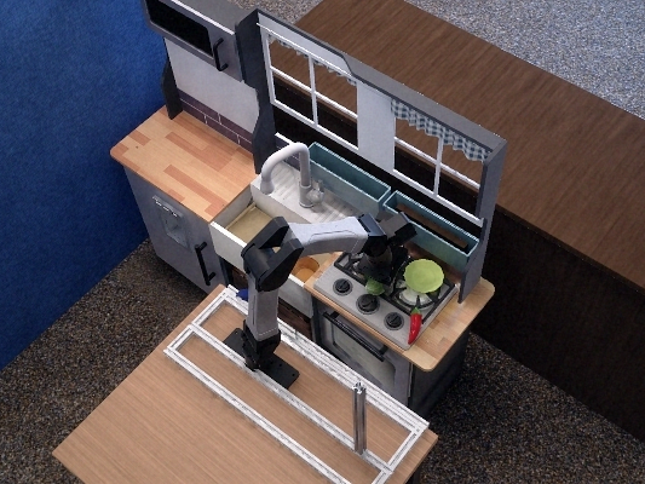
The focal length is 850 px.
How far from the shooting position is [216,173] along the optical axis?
233.4 cm

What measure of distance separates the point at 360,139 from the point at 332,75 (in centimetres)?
37.7

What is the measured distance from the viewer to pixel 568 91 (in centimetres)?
224.9

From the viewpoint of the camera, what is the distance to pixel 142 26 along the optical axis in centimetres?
229.1

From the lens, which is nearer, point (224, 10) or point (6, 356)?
point (224, 10)

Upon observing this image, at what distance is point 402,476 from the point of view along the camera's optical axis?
1836mm

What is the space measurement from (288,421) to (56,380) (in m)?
0.991

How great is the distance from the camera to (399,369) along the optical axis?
2095 millimetres

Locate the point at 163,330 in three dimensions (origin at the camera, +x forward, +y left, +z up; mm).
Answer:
(2671, 495, -278)

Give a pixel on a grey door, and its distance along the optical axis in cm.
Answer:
(166, 235), 253.2 cm

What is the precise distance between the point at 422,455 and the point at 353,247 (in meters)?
0.488

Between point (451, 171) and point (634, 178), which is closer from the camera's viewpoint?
point (451, 171)

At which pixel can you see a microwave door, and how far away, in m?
[173, 22], 2.071 m

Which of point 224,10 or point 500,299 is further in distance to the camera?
point 500,299

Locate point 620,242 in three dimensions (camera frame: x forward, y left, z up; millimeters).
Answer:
(1972, -696, -1)

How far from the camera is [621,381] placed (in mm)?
2251

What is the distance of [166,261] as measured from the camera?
9.047ft

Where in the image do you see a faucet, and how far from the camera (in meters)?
[304, 170], 2.142 meters

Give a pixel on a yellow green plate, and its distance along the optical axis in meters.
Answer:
(421, 276), 2.076 meters

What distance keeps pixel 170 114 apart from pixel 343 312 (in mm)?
809

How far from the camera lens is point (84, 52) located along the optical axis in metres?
2.175
